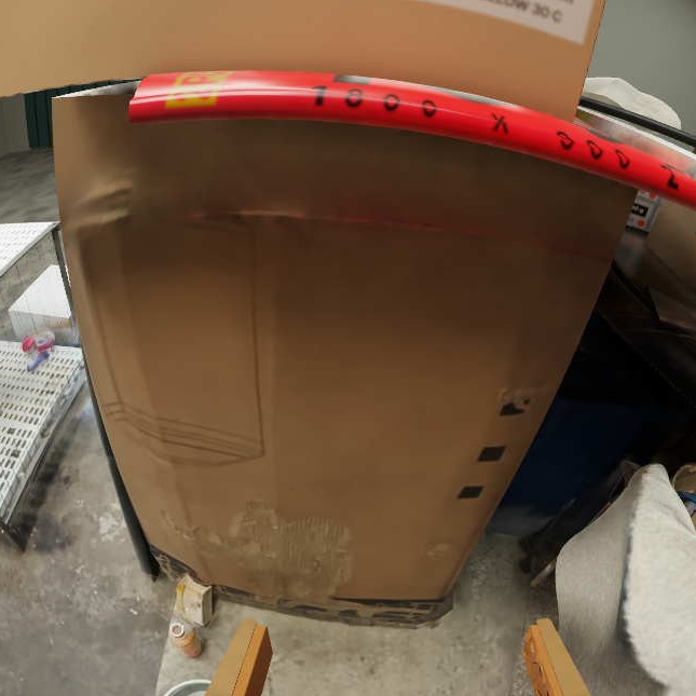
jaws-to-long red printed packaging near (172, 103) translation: Left by 0.101m, up by 0.181m, forward by 0.100m.
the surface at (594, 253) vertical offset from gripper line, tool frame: Up by 0.118m.
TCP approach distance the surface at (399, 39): 0.131m.
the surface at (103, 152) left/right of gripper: Left.
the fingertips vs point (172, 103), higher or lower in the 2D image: Lower.
